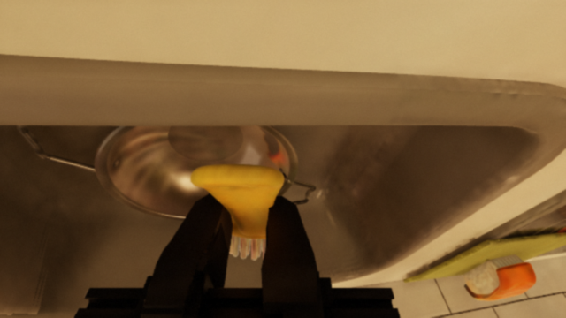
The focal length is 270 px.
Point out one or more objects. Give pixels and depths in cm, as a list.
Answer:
- yellow brush (256, 197): 9.7 cm
- green cloth (476, 253): 18.9 cm

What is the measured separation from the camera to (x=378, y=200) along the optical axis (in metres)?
0.20

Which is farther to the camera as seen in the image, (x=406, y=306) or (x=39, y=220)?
(x=406, y=306)

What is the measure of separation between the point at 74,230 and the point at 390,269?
0.772ft

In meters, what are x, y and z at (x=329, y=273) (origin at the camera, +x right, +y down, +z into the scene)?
(0.035, 0.086, 0.200)

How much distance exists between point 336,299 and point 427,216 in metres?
0.09

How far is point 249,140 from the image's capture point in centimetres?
16.2

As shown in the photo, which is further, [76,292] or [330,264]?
[330,264]

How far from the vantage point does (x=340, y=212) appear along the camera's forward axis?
0.22 meters

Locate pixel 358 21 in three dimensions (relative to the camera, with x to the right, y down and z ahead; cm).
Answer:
(1.4, -2.5, 4.9)

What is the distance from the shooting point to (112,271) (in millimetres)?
172

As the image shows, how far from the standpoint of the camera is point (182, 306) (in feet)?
0.24

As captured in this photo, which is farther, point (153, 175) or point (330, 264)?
point (330, 264)

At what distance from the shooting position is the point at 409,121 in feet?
0.22

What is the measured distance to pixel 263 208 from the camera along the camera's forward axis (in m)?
0.11

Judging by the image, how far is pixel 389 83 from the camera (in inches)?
2.31

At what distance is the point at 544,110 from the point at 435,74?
3.8 cm
